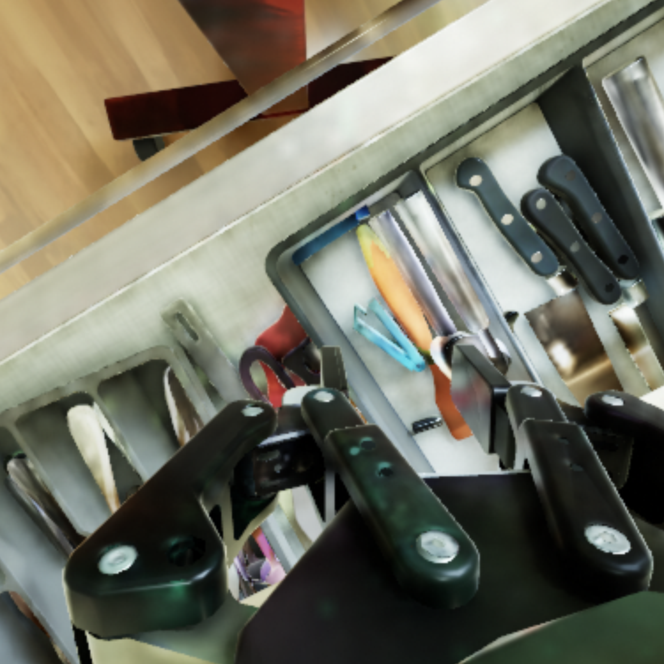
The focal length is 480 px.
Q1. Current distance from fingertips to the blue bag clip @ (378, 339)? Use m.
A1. ~0.159 m.

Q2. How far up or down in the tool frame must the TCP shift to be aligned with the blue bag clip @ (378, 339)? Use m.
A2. 0.046 m down.

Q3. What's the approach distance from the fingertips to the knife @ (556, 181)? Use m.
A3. ~0.155 m.

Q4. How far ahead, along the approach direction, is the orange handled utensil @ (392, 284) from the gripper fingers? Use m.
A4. ~0.154 m.

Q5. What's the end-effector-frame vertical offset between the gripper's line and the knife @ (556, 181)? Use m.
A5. 0.059 m up.

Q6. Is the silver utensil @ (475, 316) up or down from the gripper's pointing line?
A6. Down.

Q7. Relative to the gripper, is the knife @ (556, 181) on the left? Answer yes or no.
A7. No.

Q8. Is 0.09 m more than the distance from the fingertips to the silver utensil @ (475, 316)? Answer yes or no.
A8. No.

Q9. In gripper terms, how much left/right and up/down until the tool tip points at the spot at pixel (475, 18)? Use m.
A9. 0.028 m right / 0.119 m up.

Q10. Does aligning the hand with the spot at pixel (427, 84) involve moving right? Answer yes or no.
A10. Yes.

